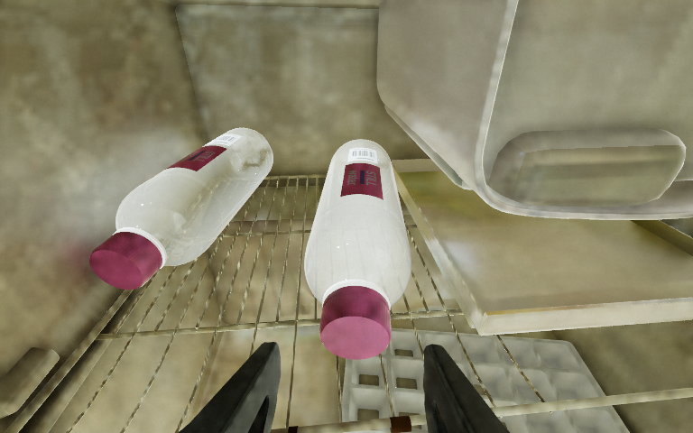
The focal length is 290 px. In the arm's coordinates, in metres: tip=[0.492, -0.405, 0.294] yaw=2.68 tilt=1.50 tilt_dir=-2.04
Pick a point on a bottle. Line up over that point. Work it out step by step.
Bottle: pixel (211, 179)
Where the gripper would land: below the picture
Gap right in the picture ≈ -0.104 m
Gap up in the picture ≈ 0.133 m
Picture right, in the arm's axes = (cos(yaw), sin(yaw)) = (cos(2.68), sin(2.68)) = (-0.895, 0.445)
Picture up, in the arm's axes = (-sin(yaw), cos(yaw)) = (-0.445, -0.895)
Move = gap right × picture right + gap up × picture up = -0.104 × (-0.895, 0.445) + 0.133 × (-0.445, -0.895) = (0.034, -0.165) m
New position = tip + move = (0.492, -0.405) + (0.034, -0.165) = (0.526, -0.570) m
Length of the move = √(0.034² + (-0.165)²) = 0.168 m
Lined up already (within 0.02 m)? 0.168 ≥ 0.02, so no
